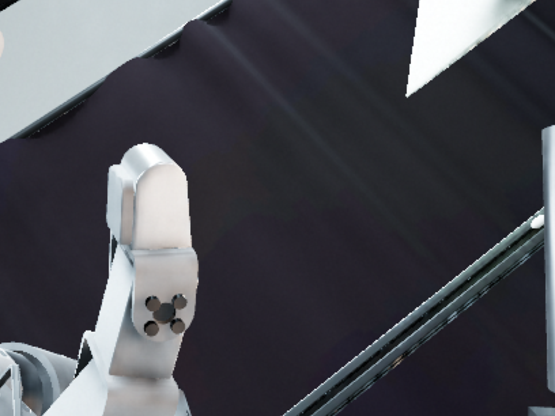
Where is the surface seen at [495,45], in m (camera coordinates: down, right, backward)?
(-0.389, 0.522, -1.897)

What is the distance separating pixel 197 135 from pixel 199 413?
63.1 cm

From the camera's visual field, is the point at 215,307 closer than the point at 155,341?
No

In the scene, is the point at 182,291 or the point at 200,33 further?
the point at 200,33

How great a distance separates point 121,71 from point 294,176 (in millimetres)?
507

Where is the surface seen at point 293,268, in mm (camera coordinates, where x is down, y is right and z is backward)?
(126, 33, -1667)

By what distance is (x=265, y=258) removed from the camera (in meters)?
1.683

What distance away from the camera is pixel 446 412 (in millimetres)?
1528

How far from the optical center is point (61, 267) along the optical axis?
1.749m

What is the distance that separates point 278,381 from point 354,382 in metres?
0.473

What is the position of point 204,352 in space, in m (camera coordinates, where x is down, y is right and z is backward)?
(0.295, -0.148, -1.642)

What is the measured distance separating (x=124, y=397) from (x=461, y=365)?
1.435 metres

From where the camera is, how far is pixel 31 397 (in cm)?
30.8

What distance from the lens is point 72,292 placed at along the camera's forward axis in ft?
5.673

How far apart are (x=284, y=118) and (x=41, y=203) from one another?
0.577 meters

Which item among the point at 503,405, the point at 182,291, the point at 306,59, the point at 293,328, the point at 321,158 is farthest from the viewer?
the point at 306,59

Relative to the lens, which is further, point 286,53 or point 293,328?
point 286,53

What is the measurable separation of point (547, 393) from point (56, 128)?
4.086 feet

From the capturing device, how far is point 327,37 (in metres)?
1.959

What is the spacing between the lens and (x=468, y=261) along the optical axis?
5.472 feet

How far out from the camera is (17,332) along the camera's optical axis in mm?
1693

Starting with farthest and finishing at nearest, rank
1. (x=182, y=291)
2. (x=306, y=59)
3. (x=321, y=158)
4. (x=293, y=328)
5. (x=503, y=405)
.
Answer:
(x=306, y=59), (x=321, y=158), (x=293, y=328), (x=503, y=405), (x=182, y=291)

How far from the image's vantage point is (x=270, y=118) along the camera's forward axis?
183.5 centimetres
